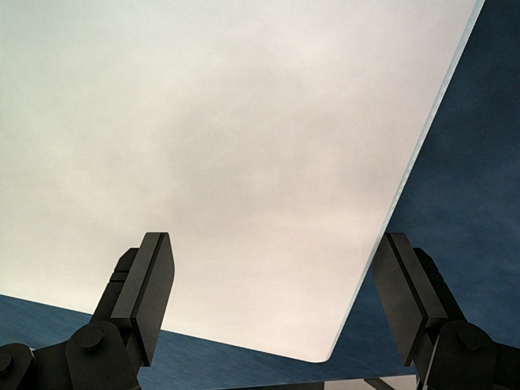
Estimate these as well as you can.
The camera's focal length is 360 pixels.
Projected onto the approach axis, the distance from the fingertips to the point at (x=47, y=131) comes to 0.8 centimetres.
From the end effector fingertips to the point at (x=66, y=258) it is 10.6 centimetres.
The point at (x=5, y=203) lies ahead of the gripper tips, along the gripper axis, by 2.4 centimetres.
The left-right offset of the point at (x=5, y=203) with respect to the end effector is 11.0 centimetres left.
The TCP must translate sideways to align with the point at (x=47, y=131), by 7.2 centimetres left.
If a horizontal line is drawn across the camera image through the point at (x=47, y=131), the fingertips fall below it.
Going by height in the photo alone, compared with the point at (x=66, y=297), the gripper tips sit higher.
